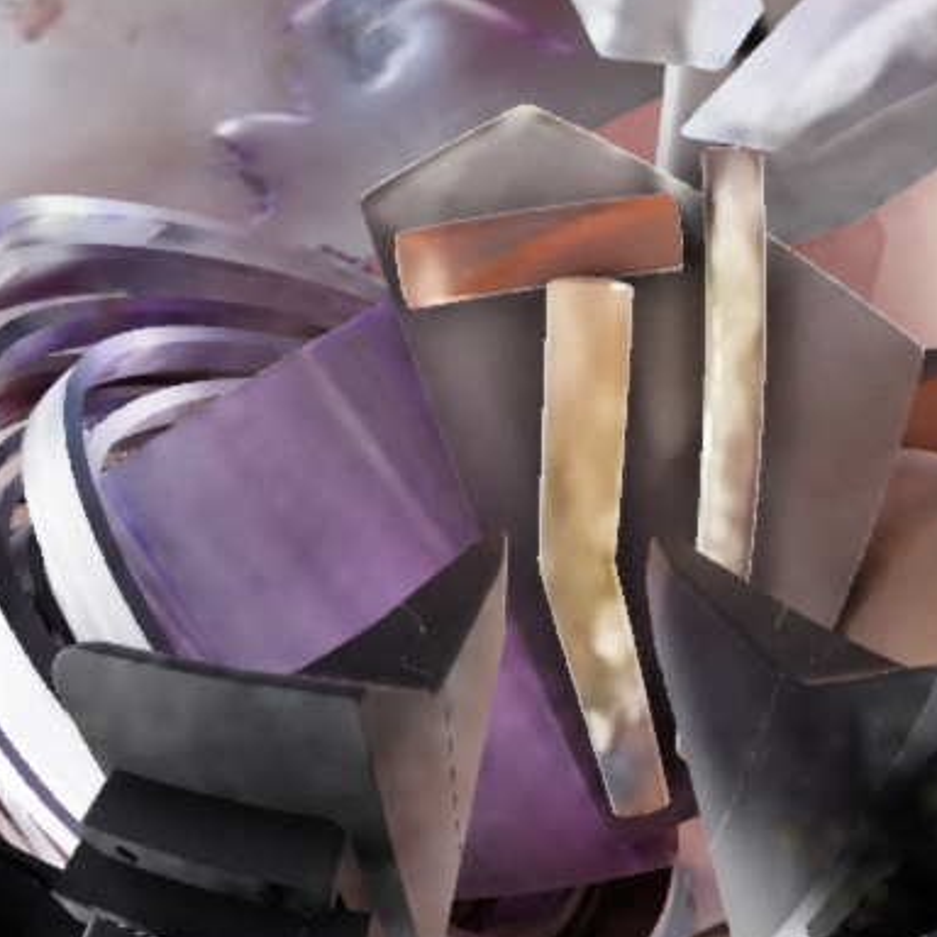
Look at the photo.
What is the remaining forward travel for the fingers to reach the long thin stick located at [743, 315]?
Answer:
3.5 centimetres.
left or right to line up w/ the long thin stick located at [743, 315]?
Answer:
Right!
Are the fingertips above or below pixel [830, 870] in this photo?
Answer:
The fingertips appear above pixel [830, 870] in the photo.
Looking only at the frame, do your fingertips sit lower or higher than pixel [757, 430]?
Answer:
The fingertips are lower in the frame.
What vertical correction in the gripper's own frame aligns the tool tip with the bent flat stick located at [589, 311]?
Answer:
It's 4.3 centimetres up.
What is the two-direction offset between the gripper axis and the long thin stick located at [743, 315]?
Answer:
Go 4.0 centimetres to the right and 4.2 centimetres up.
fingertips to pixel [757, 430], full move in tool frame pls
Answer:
The fingertips will meet pixel [757, 430] after a gripper-frame move of 4.5 centimetres to the right, 1.5 centimetres up and 3.2 centimetres forward.
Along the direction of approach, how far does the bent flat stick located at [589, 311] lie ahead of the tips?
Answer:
About 2.8 centimetres along the axis.
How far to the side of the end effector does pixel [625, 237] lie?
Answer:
Best guess: 1.2 centimetres to the right.
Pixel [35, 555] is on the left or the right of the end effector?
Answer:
Left, that's it.
